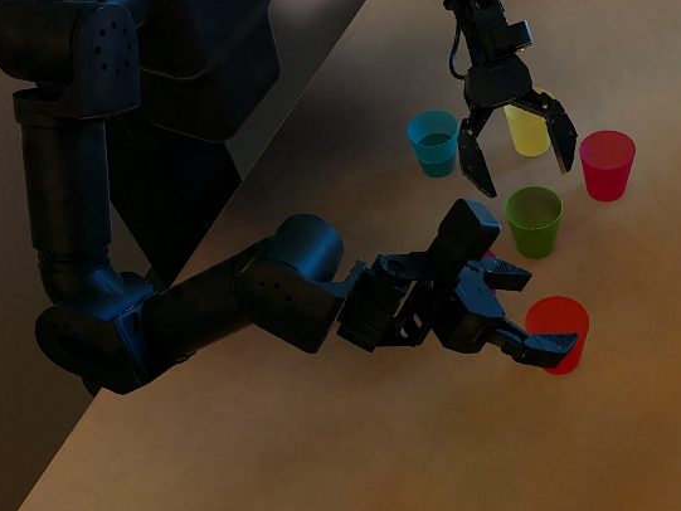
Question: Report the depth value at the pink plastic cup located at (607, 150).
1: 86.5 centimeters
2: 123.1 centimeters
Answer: 2

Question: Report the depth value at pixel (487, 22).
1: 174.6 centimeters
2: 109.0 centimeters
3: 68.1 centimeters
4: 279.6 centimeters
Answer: 2

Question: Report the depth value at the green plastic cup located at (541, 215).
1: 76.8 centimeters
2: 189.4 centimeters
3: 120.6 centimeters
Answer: 3

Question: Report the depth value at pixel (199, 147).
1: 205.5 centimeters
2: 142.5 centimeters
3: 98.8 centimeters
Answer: 2

